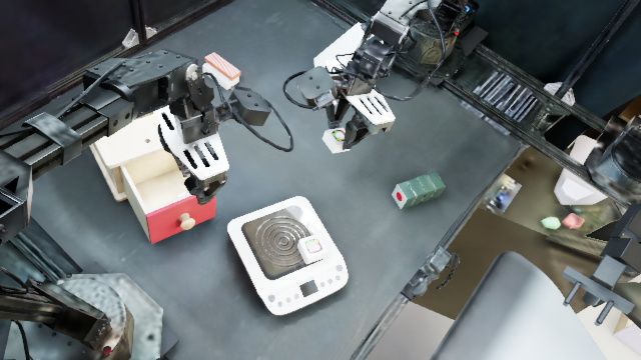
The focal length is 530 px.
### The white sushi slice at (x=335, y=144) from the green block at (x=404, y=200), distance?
~189 mm

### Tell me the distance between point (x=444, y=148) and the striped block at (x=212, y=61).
~514 mm

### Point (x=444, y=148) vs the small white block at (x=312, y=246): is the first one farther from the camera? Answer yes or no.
Yes

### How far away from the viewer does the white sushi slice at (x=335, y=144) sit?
~888 mm

